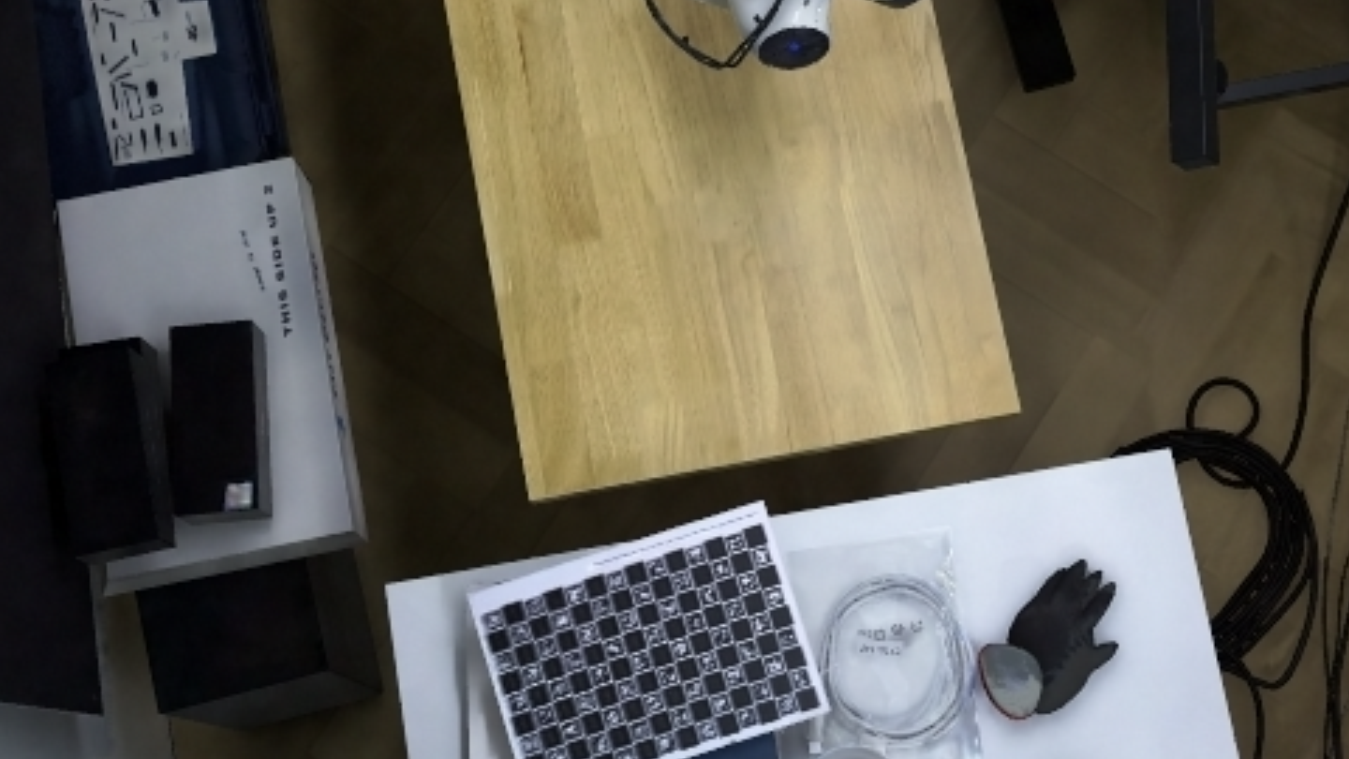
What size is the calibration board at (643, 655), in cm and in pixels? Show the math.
Real span: about 29.7 cm
Edges: (498, 702), (797, 606)
Span in the image = sqrt((797 - 498)^2 + (702 - 606)^2) = 314 px
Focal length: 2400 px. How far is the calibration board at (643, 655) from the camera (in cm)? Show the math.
Depth = focal length * real span / span in the image = 2400 * 29.7 / 314 = 227.0 cm
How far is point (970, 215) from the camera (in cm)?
253.2
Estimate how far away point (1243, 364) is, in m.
3.187
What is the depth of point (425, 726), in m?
2.346
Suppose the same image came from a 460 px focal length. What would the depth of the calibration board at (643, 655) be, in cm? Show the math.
Depth = focal length * real span / span in the image = 460 * 29.7 / 314 = 43.5 cm
